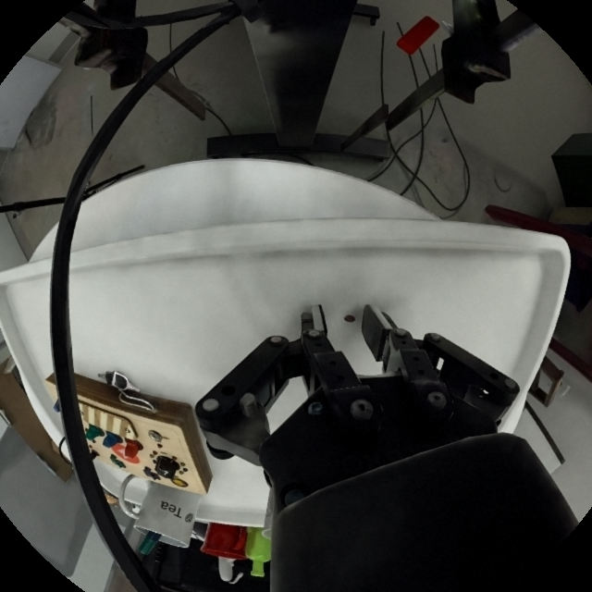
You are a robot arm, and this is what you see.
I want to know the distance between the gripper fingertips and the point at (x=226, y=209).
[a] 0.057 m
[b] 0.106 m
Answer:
[b] 0.106 m
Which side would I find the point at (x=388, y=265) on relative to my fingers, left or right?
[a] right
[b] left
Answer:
[a] right
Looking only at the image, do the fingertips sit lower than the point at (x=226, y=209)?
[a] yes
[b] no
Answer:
[a] yes
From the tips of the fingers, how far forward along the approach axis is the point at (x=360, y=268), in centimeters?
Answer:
0.7 cm
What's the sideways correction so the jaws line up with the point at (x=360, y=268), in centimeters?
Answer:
1.2 cm right
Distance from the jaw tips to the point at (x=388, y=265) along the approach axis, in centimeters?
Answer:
0.7 cm
